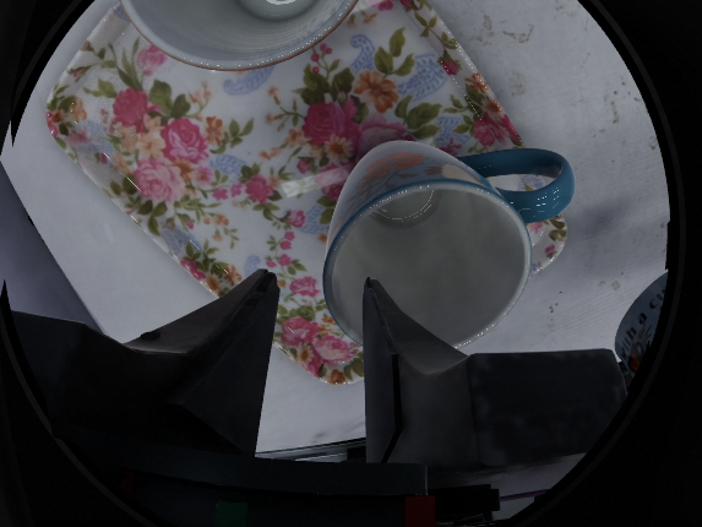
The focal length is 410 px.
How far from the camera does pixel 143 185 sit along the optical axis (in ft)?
0.780

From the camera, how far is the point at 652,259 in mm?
287

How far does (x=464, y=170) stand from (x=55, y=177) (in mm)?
264

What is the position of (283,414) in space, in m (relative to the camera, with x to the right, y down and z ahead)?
(-0.061, 0.142, 0.366)

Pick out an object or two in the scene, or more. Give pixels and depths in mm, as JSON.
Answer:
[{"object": "blue cup", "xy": [396, 193], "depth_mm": 135}]

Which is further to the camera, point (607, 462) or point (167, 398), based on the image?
point (167, 398)

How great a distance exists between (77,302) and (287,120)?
11.38 inches

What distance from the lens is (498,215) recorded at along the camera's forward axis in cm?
16.9

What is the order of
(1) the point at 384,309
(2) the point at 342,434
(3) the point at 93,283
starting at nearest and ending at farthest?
(1) the point at 384,309, (3) the point at 93,283, (2) the point at 342,434

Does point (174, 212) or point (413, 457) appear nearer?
point (413, 457)

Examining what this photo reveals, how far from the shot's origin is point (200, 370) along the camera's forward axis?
76mm

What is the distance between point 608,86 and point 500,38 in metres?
0.083

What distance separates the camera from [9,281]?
0.262 m

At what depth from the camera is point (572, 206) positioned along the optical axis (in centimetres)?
25.9

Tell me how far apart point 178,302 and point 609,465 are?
0.313 m

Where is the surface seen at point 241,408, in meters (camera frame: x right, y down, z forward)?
(-0.029, 0.039, 0.104)

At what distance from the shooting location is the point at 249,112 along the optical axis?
217 millimetres

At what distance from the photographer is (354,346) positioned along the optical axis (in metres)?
0.314
